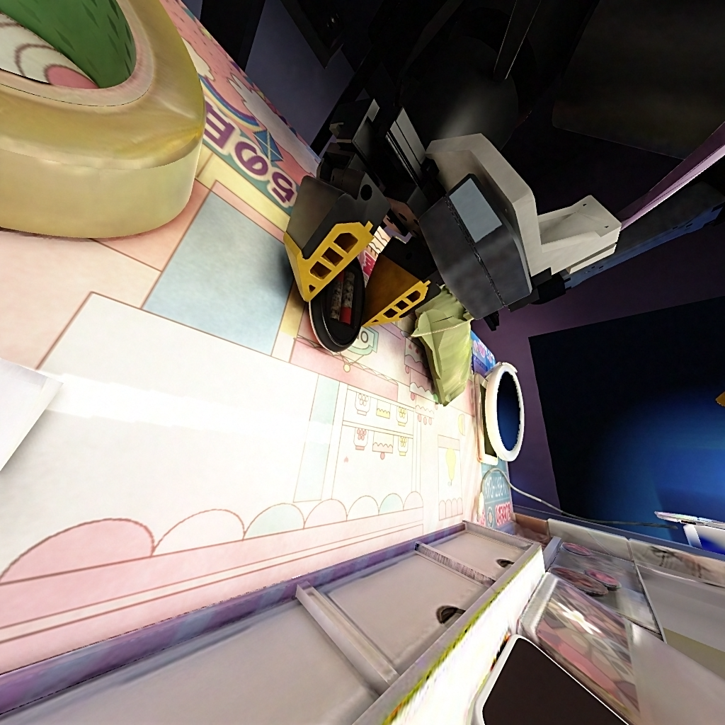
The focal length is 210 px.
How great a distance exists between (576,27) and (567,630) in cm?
33.8

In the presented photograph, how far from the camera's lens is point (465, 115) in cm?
10.1

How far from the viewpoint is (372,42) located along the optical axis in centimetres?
42.3

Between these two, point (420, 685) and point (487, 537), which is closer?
point (420, 685)

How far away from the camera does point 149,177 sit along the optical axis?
0.080 metres

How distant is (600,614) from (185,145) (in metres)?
0.405

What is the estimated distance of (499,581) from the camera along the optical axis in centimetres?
14.4

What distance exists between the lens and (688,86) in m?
0.073

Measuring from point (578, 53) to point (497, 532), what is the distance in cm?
37.0

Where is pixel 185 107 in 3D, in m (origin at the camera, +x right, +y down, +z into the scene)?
(-0.073, -0.105, 0.088)

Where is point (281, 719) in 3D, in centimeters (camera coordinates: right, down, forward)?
(-2.5, 11.0, 6.6)

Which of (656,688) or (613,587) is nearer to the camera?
(656,688)

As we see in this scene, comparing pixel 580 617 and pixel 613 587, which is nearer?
pixel 580 617

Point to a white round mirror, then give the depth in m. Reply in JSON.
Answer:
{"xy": [500, 430], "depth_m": 0.349}

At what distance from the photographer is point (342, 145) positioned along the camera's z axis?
10.9 cm

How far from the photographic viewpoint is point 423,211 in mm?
111

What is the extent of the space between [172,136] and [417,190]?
10.2 centimetres

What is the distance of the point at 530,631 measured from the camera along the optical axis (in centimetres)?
13.5
